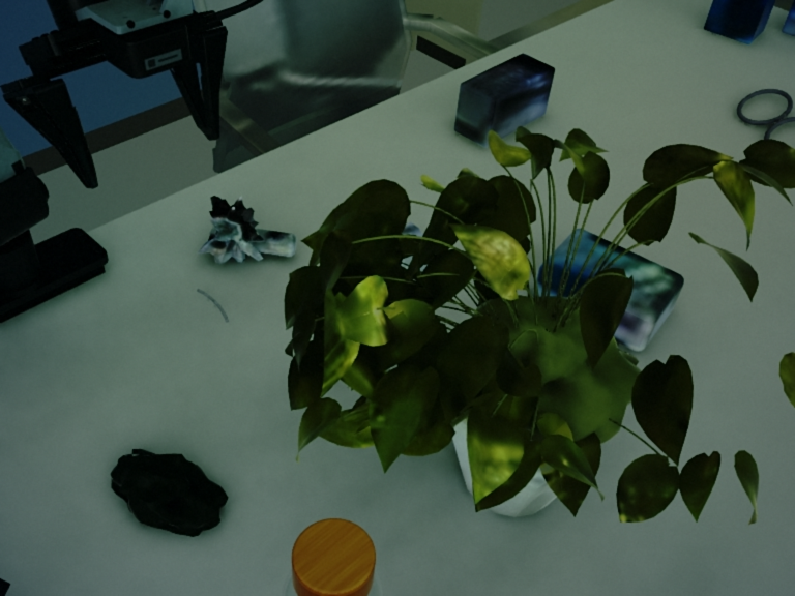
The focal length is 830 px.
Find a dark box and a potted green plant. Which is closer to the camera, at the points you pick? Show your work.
Dark box: pixel (527, 86), depth ≈ 120.2 cm
Potted green plant: pixel (547, 358), depth ≈ 63.3 cm
Compare the depths: 63.3 < 120.2
Closer to the camera: potted green plant
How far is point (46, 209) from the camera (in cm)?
84.5
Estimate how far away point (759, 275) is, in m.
1.044
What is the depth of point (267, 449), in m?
0.798
